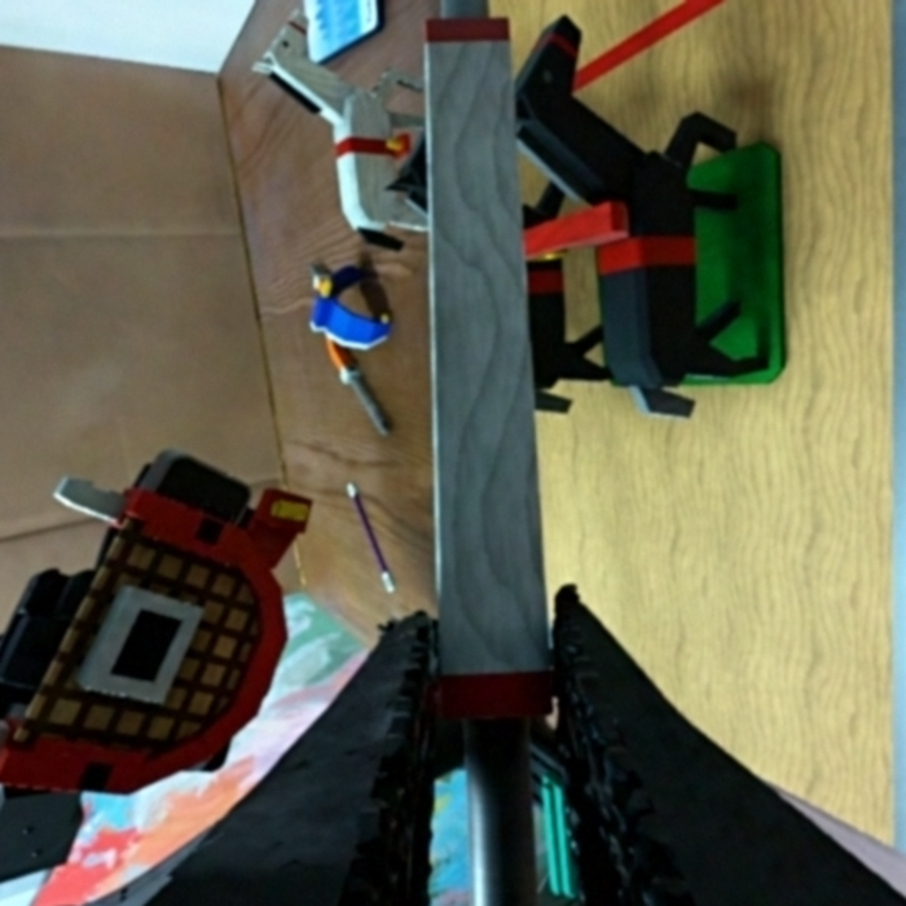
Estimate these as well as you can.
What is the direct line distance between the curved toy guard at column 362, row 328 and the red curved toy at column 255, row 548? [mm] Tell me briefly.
About 436 mm apart.

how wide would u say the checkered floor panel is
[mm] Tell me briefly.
roughly 54 mm

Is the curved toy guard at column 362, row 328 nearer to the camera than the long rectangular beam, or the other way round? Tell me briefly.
It's the long rectangular beam.

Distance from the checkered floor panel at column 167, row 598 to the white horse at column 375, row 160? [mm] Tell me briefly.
It comes to 358 mm.

